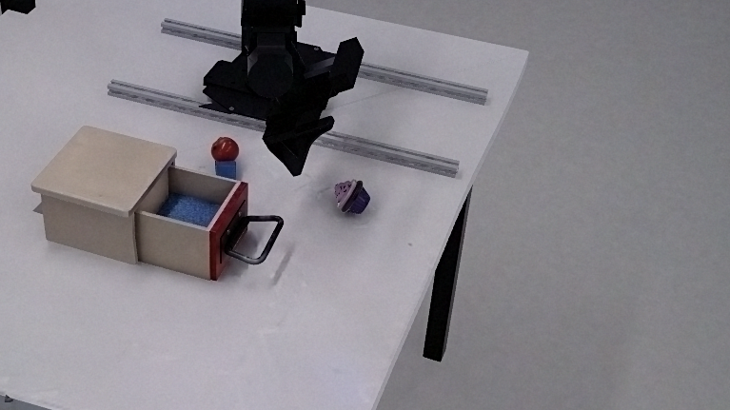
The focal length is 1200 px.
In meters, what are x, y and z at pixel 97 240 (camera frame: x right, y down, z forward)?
(-0.363, 0.048, 1.614)

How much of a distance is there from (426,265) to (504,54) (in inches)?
22.91

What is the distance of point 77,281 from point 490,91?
2.573 feet

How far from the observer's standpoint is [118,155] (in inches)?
64.47

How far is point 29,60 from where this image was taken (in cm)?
198.8

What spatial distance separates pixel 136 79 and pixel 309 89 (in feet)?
1.556

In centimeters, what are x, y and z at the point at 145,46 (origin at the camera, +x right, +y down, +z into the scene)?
(-37.9, -27.4, 204.6)

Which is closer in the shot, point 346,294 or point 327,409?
point 327,409

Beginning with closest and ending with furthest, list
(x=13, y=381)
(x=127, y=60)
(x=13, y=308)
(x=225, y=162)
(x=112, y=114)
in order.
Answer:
(x=13, y=381), (x=13, y=308), (x=225, y=162), (x=112, y=114), (x=127, y=60)

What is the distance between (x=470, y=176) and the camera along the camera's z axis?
1829mm

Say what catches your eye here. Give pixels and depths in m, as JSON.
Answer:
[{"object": "cupcake", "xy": [355, 193], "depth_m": 1.707}, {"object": "wooden drawer box", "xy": [95, 186], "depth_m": 1.582}]

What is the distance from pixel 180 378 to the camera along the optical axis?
1474 mm

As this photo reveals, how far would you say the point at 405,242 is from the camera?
170.1cm

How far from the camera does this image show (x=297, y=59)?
5.237ft

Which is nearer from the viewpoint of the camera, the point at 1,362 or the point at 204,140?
the point at 1,362

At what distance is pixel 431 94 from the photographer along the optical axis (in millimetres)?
1992

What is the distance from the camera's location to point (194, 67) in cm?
200.7

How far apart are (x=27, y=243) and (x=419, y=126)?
646 mm
